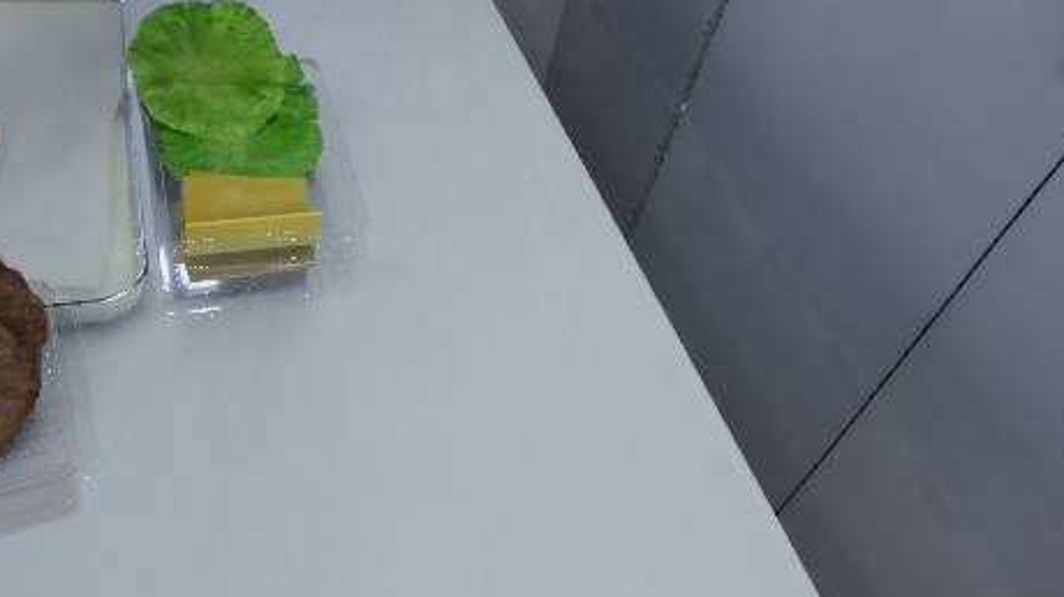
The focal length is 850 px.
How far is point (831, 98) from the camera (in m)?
0.828
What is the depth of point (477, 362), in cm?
59.1
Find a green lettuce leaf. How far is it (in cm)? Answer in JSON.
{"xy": [172, 49], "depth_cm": 60.8}
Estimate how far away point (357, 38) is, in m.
0.830
